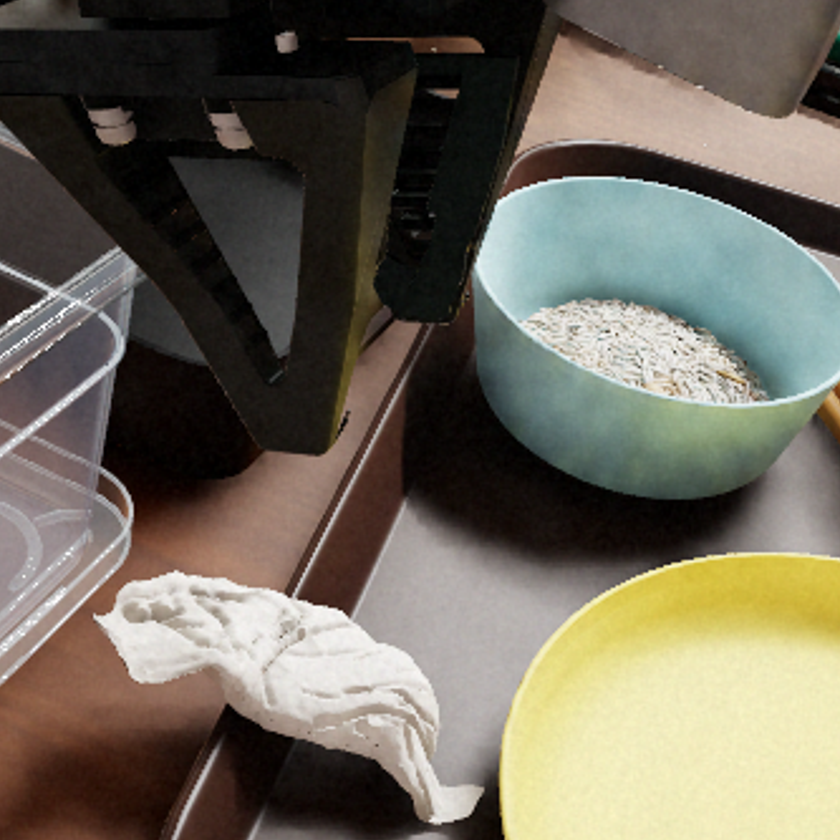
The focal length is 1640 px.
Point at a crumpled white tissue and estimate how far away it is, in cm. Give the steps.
Pixel: (235, 631)
Opposite edges: (121, 588), (436, 742)
Span in pixels = √((436 - 121)² + (742 - 588)²) = 351 px
Physical span ≈ 7.9 cm
Depth = focal length × physical span / span in pixels = 1640 × 7.9 / 351 = 36.9 cm
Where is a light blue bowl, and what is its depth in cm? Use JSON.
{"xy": [669, 238], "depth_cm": 54.3}
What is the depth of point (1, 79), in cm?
25.2
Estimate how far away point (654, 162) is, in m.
0.63
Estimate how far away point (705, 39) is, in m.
0.24
